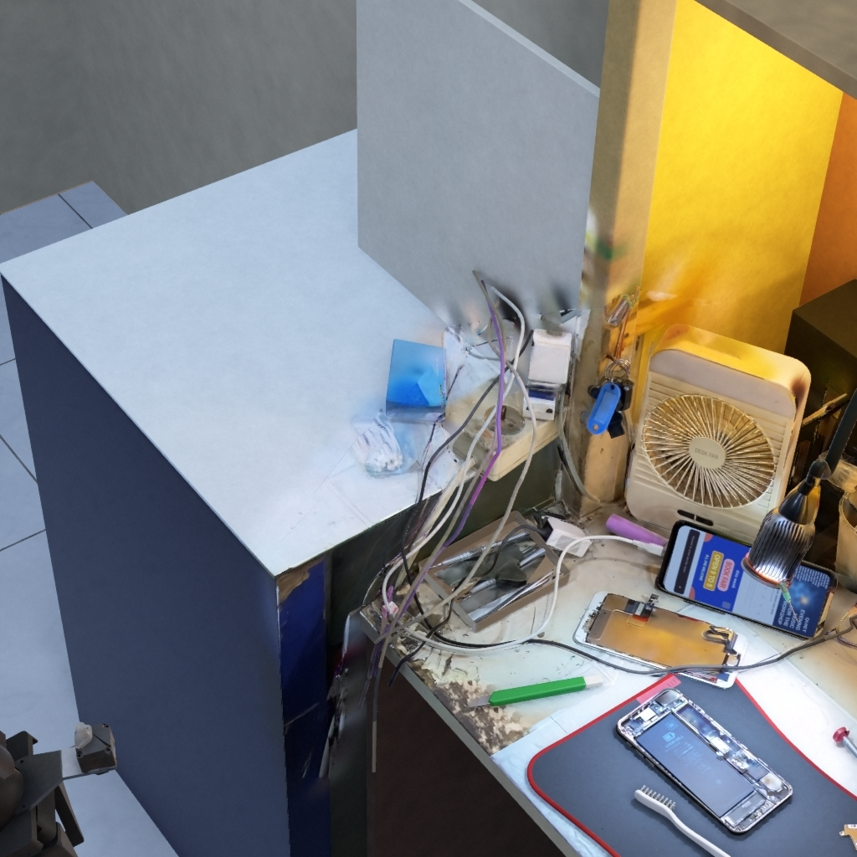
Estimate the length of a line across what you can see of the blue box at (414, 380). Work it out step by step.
Real span ≈ 5.9 cm
Endpoints: (389, 377), (446, 384)
Span in pixels = sqrt((446 - 389)^2 + (384 - 377)^2) = 57 px
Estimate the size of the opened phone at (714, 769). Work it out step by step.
Real span ≈ 15.6 cm
Endpoints: (640, 705), (767, 815)
Span in pixels = sqrt((767 - 640)^2 + (815 - 705)^2) = 168 px
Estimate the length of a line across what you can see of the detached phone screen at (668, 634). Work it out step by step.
Real span ≈ 15.6 cm
Endpoints: (587, 609), (743, 658)
Span in pixels = sqrt((743 - 587)^2 + (658 - 609)^2) = 164 px
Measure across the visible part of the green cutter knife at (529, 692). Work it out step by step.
Real span ≈ 12.7 cm
Endpoints: (470, 703), (603, 680)
Span in pixels = sqrt((603 - 470)^2 + (703 - 680)^2) = 135 px
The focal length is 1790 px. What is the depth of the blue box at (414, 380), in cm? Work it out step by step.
Distance = focal length * real span / span in pixels = 1790 * 5.9 / 57 = 185.3 cm
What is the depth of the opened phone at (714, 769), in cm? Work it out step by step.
Distance = focal length * real span / span in pixels = 1790 * 15.6 / 168 = 166.2 cm
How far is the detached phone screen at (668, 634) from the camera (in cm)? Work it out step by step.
Distance = focal length * real span / span in pixels = 1790 * 15.6 / 164 = 170.3 cm
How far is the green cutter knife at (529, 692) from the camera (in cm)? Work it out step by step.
Distance = focal length * real span / span in pixels = 1790 * 12.7 / 135 = 168.4 cm
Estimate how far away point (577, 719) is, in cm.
165.3
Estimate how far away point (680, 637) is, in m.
1.721
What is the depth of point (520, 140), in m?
1.673
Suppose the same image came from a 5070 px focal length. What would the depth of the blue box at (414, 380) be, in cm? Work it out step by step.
Distance = focal length * real span / span in pixels = 5070 * 5.9 / 57 = 524.8 cm
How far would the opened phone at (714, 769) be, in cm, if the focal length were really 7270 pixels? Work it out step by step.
Distance = focal length * real span / span in pixels = 7270 * 15.6 / 168 = 675.1 cm
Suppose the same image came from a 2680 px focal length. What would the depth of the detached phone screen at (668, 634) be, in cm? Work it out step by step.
Distance = focal length * real span / span in pixels = 2680 * 15.6 / 164 = 254.9 cm
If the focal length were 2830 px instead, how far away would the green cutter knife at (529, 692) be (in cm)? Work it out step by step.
Distance = focal length * real span / span in pixels = 2830 * 12.7 / 135 = 266.2 cm
